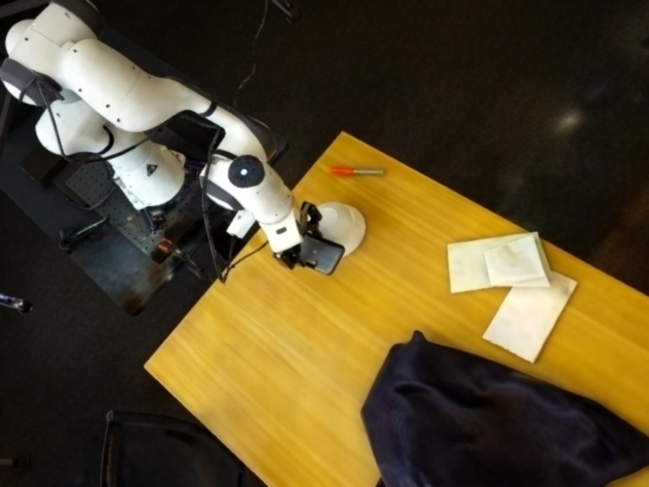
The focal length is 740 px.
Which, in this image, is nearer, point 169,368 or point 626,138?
point 169,368

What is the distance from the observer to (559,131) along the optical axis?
251.6 centimetres

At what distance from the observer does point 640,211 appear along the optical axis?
2.295 metres

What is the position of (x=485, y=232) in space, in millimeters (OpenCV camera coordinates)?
(353, -25, 1616)

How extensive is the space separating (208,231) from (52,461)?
1.595 m

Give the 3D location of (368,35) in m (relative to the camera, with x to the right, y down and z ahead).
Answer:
(0.180, -0.843, 2.996)

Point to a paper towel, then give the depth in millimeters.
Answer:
(503,271), 1530 millimeters

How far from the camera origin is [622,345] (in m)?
1.416

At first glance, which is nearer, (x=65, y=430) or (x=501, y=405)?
(x=501, y=405)

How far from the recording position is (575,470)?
51.29 inches

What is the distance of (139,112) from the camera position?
130.5cm

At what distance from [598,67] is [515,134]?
1.243 feet

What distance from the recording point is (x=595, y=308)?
1.465m

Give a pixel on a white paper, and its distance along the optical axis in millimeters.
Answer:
[527,337], 1473 millimeters

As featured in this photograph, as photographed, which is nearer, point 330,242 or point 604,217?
point 330,242

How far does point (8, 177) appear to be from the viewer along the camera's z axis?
2209mm

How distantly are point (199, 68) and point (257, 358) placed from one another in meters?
1.922

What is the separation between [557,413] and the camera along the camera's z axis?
4.434 ft

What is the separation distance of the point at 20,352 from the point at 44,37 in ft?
6.091
